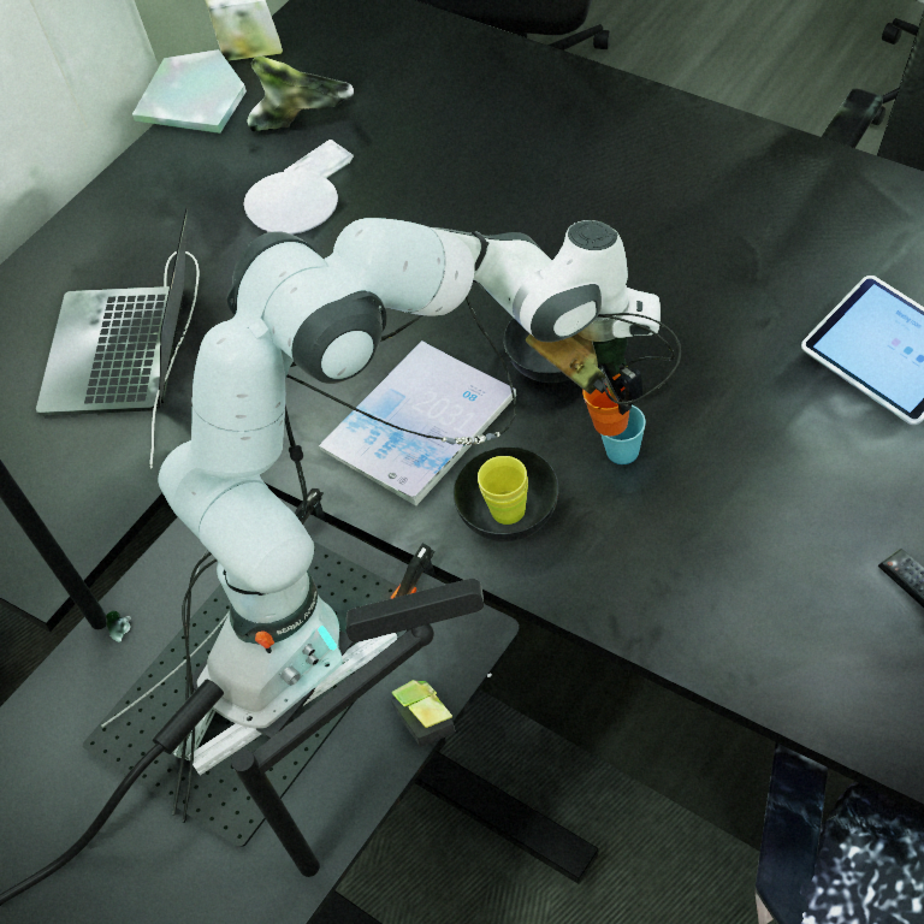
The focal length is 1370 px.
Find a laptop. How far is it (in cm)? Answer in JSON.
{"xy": [95, 365], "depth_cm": 245.9}
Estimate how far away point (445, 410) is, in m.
2.367
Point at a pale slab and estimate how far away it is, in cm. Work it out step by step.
Pixel: (172, 100)
Edges: (151, 81), (244, 95)
Apparent size = sqrt((244 - 151)^2 + (95 - 81)^2) = 94 px
Real size: about 20.6 cm
Depth = focal length * real size / apparent size = 1370 * 20.6 / 94 = 300.2 cm
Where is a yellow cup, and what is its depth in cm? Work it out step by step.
Pixel: (511, 472)
Edges: (477, 478), (526, 478)
Apparent size = 526 - 477 = 49 px
Real size: about 7.8 cm
Depth = focal length * real size / apparent size = 1370 * 7.8 / 49 = 218.1 cm
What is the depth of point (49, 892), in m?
1.893
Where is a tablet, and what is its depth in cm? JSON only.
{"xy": [872, 319], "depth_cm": 240.1}
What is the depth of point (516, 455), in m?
2.271
